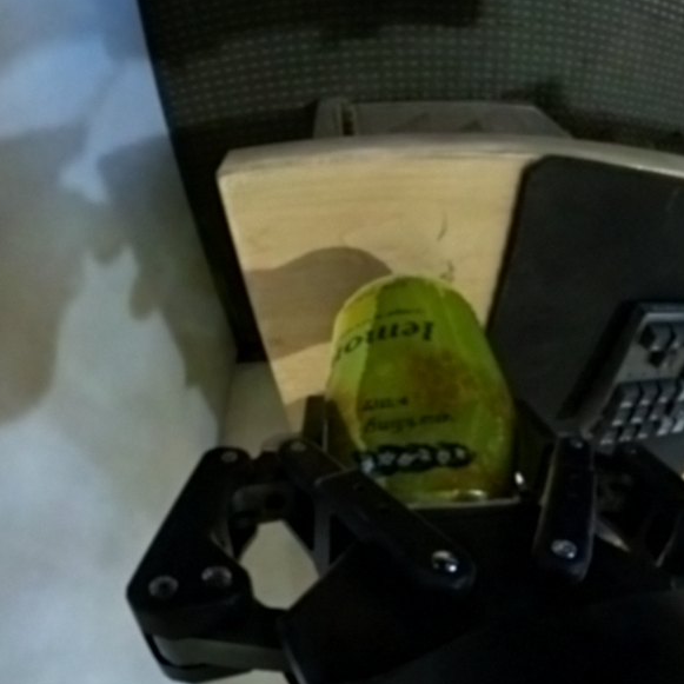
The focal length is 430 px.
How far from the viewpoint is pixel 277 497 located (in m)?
0.112

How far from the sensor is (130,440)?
64.5 centimetres

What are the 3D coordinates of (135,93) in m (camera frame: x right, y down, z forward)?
(-0.398, -0.484, 0.682)

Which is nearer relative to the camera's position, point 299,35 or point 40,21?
point 40,21

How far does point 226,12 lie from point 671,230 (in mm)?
884

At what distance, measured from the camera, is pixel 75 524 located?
467 millimetres

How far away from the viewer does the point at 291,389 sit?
30.3 cm

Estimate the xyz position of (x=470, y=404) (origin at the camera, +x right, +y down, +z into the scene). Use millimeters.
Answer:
(43, 21, 140)

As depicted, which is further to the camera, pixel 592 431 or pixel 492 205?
pixel 592 431

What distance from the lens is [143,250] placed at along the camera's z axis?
2.430 ft

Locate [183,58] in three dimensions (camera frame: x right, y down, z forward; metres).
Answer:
(-0.340, -0.607, 0.748)

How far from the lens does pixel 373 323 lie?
168 mm

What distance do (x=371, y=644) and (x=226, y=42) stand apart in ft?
3.230

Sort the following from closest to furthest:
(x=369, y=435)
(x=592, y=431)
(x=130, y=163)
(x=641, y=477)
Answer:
(x=641, y=477) < (x=369, y=435) < (x=592, y=431) < (x=130, y=163)

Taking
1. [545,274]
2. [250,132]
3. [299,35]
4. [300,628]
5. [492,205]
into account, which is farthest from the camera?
[250,132]

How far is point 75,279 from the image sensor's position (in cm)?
53.6

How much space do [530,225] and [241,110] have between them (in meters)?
0.851

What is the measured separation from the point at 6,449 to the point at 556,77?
1.183m

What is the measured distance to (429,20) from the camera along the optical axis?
708mm

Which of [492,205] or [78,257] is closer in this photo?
[492,205]

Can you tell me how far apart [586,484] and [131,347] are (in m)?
0.727

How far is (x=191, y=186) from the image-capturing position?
969mm

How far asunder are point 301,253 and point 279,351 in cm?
7.6
